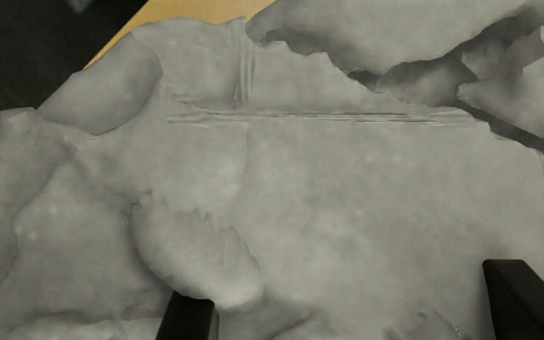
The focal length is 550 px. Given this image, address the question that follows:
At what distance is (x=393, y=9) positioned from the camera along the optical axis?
10.3cm

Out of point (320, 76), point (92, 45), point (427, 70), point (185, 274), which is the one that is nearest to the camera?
point (185, 274)

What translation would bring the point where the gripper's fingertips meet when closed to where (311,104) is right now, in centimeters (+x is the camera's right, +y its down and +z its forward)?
(-0.7, -3.7, 0.2)

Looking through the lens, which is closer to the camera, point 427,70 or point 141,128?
point 141,128

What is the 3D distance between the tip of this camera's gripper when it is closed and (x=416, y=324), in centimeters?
1.8

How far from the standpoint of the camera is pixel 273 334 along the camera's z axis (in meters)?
0.089

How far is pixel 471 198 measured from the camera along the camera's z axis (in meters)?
0.100

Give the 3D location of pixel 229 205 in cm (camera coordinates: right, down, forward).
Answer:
(-0.7, 0.6, 9.3)

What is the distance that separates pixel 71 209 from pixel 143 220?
0.040 ft

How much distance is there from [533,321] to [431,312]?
0.049ft

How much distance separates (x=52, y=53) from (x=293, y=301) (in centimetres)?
104.0

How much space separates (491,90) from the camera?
11.0cm

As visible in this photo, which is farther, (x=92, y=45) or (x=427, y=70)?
(x=92, y=45)

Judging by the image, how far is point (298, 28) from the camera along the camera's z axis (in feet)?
0.340

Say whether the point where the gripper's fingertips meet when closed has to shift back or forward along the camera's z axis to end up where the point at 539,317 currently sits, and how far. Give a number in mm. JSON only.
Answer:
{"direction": "back", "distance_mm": 24}

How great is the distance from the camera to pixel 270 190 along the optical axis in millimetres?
96

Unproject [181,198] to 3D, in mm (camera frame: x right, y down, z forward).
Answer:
(-14, 4, 86)

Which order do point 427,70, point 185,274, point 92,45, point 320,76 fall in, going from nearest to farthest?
point 185,274
point 320,76
point 427,70
point 92,45

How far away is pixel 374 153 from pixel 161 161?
3.9 centimetres

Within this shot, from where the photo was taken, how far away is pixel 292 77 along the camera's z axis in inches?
3.99

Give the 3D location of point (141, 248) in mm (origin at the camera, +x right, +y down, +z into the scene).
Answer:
(-20, 12, 82)

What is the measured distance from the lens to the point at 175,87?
0.095m

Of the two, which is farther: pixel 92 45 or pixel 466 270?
pixel 92 45

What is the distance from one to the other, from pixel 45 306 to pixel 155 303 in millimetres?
18

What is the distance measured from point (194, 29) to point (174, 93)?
0.015 m

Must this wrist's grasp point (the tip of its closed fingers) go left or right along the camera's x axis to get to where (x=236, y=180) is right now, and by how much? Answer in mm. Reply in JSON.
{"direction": "left", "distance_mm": 20}

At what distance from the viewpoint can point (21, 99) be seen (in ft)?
3.417
